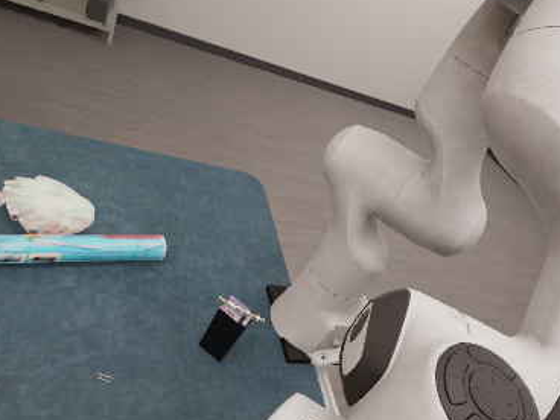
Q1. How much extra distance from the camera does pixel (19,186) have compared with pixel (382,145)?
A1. 107 mm

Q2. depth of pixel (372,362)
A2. 319 mm

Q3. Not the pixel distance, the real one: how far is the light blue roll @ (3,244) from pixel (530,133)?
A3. 702 mm

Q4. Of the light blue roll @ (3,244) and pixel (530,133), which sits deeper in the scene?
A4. the light blue roll @ (3,244)

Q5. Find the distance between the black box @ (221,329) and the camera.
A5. 691 mm

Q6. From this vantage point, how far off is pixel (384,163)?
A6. 644 mm

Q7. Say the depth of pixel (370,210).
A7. 669 mm

